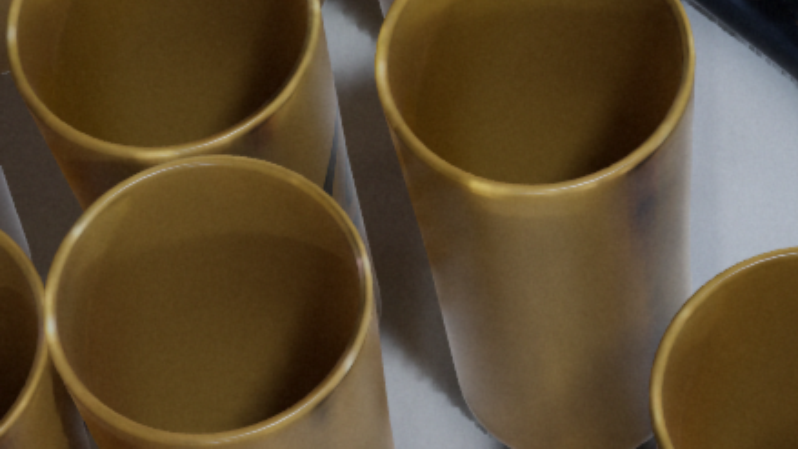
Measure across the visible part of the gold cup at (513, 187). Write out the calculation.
Actual span ≈ 6.0 cm
Endpoints: (407, 187), (690, 187)
Apparent span = 690 - 407 = 283 px
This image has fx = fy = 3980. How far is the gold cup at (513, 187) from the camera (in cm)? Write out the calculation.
Distance from the camera = focal length · actual span / apparent span = 3980 · 6.0 / 283 = 84.4 cm
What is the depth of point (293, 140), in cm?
83.1
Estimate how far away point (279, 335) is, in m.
0.863
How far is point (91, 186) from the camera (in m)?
0.832
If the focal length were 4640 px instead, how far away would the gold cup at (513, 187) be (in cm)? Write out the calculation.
Distance from the camera = focal length · actual span / apparent span = 4640 · 6.0 / 283 = 98.4 cm
